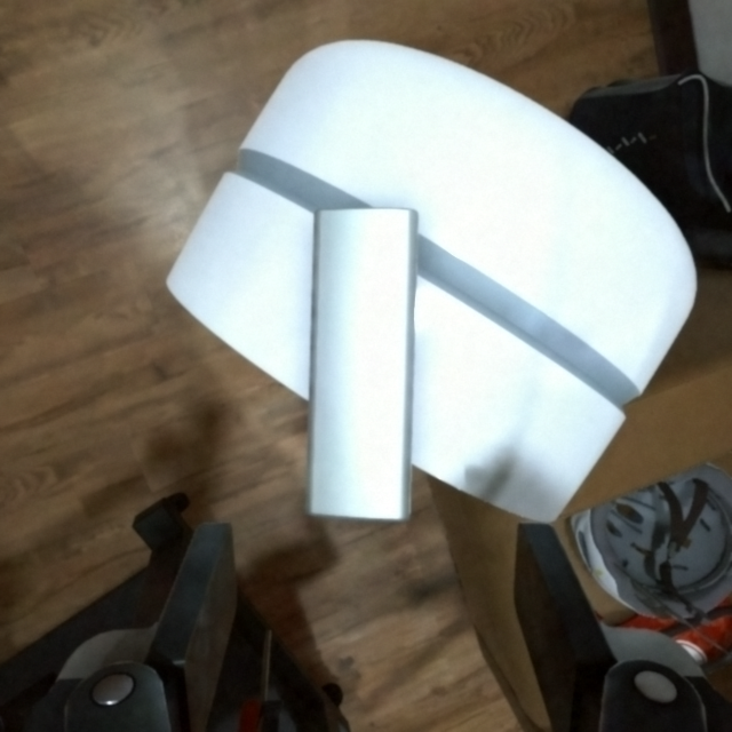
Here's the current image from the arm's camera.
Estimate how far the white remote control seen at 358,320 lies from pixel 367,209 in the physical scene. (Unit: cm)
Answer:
3.2 cm
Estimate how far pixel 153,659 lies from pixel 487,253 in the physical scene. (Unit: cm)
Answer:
13.9 cm
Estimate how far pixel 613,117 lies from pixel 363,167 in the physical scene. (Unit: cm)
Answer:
104.7 cm
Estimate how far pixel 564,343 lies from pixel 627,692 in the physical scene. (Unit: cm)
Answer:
13.1 cm
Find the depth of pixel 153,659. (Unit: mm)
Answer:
89 mm
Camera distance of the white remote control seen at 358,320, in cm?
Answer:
18.0 cm
